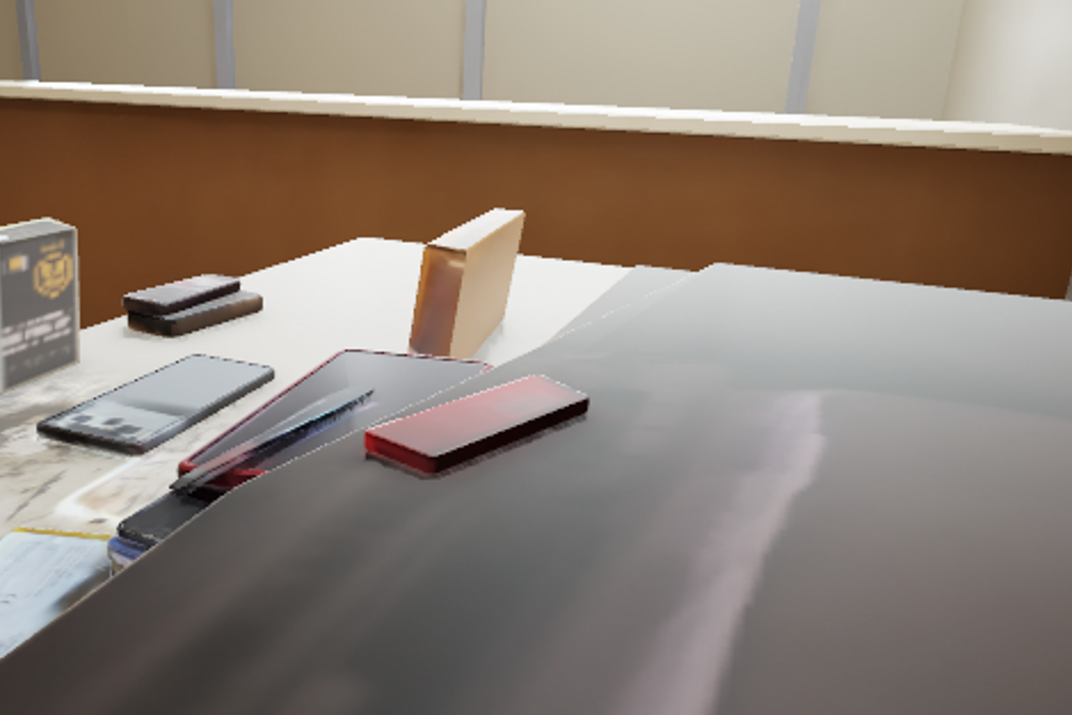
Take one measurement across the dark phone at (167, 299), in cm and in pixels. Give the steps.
Real span ≈ 10.6 cm
Opposite edges: (125, 310), (241, 281)
Span in pixels = √((241 − 125)² + (310 − 281)²) = 120 px
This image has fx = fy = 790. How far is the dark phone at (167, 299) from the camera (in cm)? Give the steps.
Distance from the camera = focal length × real span / span in pixels = 790 × 10.6 / 120 = 69.8 cm
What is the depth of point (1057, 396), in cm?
24.5
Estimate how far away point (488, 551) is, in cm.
15.2
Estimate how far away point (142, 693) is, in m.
0.11
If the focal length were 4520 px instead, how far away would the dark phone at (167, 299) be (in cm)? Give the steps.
Distance from the camera = focal length × real span / span in pixels = 4520 × 10.6 / 120 = 399.3 cm
